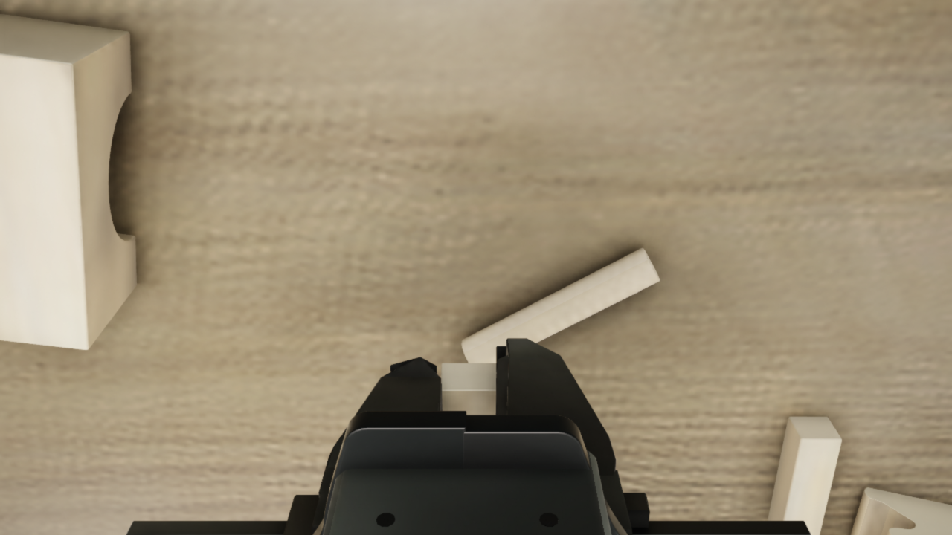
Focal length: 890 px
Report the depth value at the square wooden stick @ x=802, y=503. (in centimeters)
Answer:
The estimated depth of the square wooden stick @ x=802, y=503 from the camera is 22.8 cm.
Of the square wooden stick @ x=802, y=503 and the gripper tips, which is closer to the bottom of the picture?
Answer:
The square wooden stick @ x=802, y=503 is closer to the bottom edge than the gripper tips.
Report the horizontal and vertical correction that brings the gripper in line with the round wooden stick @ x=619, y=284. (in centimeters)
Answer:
The alignment correction needed for the round wooden stick @ x=619, y=284 in the tool frame is 3.4 cm to the right and 0.8 cm up.
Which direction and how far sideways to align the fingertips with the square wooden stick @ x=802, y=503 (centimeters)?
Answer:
The lateral offset of the square wooden stick @ x=802, y=503 from the gripper fingertips is 8.5 cm to the right.
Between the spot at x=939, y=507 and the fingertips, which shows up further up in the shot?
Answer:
In the shot, the fingertips appear further up.
